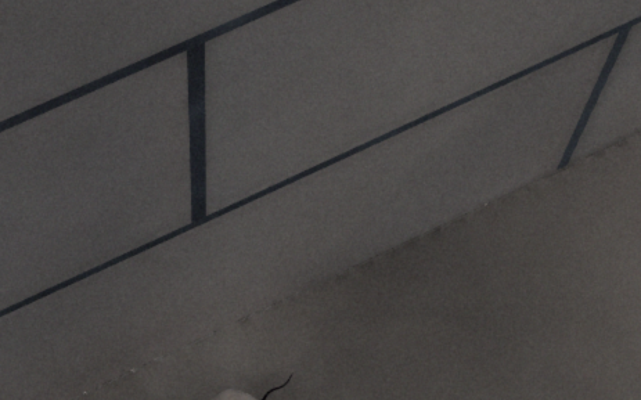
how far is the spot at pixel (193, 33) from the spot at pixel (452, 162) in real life 6.3 centimeters
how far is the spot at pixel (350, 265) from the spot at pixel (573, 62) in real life 4.0 centimeters
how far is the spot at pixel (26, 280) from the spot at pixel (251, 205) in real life 2.5 centimeters
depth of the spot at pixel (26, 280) 15.5 centimeters
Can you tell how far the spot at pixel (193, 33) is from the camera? 12.9 centimeters
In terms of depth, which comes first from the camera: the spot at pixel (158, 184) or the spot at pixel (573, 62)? the spot at pixel (158, 184)
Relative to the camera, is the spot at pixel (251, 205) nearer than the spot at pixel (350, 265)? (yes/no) yes
